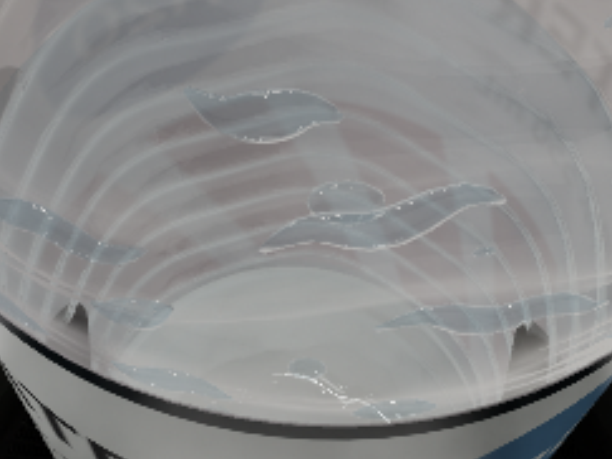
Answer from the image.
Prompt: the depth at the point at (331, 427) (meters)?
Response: approximately 0.050m

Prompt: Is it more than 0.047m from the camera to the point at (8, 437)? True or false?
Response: true

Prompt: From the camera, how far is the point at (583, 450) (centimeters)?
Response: approximately 9.3cm

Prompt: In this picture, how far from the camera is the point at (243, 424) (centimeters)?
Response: approximately 5.1cm

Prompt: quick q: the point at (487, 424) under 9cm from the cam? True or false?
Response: true

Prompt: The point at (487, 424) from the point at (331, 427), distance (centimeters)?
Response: approximately 1.0cm

